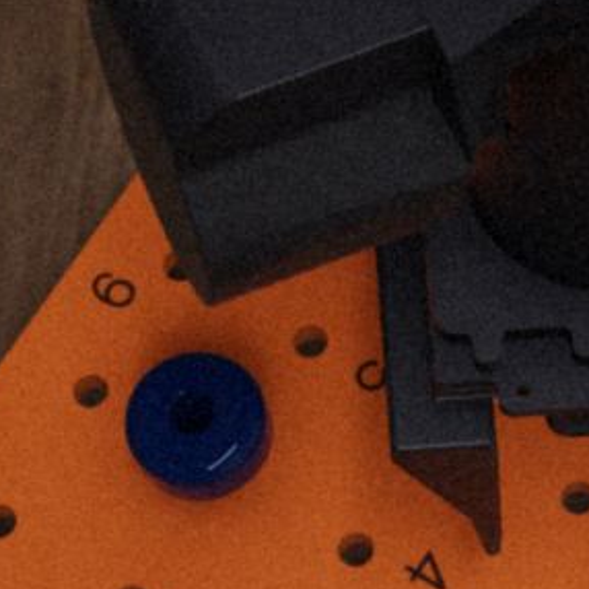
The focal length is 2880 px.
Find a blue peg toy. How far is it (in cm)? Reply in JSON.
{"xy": [227, 433], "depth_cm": 67.2}
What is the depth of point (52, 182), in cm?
75.3
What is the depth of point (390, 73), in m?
0.46
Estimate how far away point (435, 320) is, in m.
0.57
